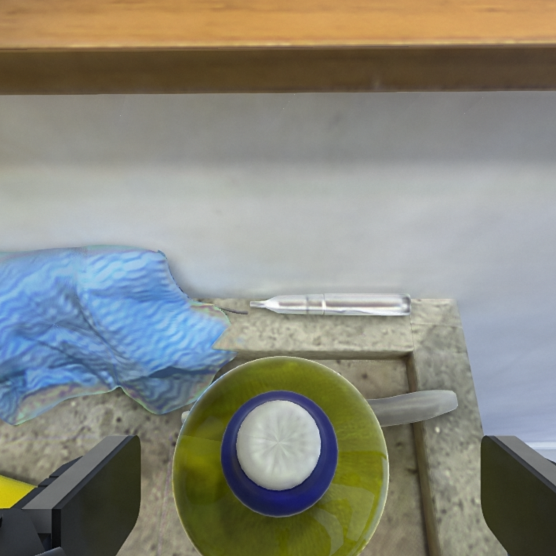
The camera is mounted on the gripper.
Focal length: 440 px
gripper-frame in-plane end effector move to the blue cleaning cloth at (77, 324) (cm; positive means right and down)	-14.0, -1.9
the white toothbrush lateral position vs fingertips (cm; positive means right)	+6.9
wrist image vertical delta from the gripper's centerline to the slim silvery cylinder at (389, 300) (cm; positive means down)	-3.2
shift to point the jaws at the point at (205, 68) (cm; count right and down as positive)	-2.9, -10.8
